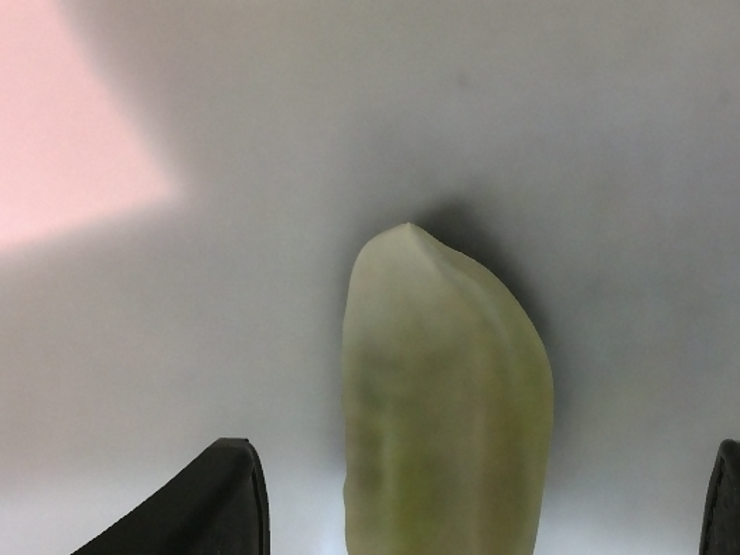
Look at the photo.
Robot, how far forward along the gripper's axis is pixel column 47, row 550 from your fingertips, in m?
0.024 meters
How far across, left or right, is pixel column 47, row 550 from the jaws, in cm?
left 7.0 centimeters
